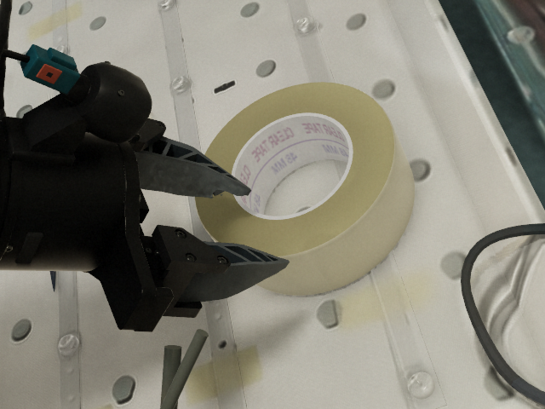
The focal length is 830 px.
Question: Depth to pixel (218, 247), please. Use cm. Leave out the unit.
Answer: 40.5

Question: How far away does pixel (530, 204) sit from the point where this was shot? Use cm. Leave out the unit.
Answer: 47.0

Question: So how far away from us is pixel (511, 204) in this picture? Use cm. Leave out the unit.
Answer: 47.9

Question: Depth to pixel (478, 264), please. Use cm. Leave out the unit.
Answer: 48.6

